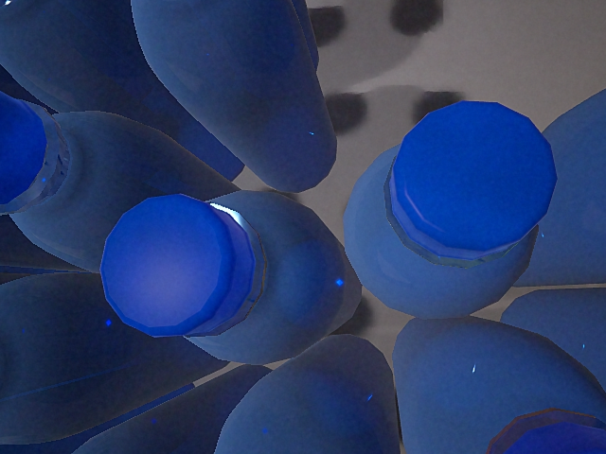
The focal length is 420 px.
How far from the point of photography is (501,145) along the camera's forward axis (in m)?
0.073

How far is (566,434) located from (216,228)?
0.071 meters

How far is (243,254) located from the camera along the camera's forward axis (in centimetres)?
8.6

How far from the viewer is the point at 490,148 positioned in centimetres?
7.3

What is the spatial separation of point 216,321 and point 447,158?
54mm

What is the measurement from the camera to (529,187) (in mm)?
71

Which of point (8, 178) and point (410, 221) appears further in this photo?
point (8, 178)

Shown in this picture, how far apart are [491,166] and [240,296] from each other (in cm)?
5.4

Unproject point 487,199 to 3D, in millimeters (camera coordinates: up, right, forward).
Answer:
(5, 31, 72)

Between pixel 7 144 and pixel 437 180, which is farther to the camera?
pixel 7 144

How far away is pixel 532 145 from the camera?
7.2 cm

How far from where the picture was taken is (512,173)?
0.235 feet

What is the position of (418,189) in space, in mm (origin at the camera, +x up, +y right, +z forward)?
(7, 20, 74)

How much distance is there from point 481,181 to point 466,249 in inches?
0.47

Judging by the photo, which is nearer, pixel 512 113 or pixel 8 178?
pixel 512 113

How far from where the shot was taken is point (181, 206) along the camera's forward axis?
0.268 ft

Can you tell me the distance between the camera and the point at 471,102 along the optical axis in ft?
0.248
